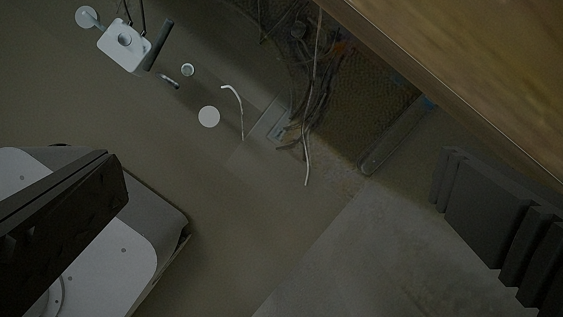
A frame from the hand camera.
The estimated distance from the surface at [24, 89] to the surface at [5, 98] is 8.2 centimeters.
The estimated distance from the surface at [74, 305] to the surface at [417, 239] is 91.1 centimeters.
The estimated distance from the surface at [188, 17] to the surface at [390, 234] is 100.0 centimeters.
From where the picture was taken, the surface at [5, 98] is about 100.2 centimeters away.
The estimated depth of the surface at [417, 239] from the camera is 57.8 centimeters.
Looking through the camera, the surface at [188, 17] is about 98.6 centimeters away.
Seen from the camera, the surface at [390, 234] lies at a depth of 66.9 centimeters.
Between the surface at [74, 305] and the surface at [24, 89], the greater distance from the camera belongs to the surface at [24, 89].
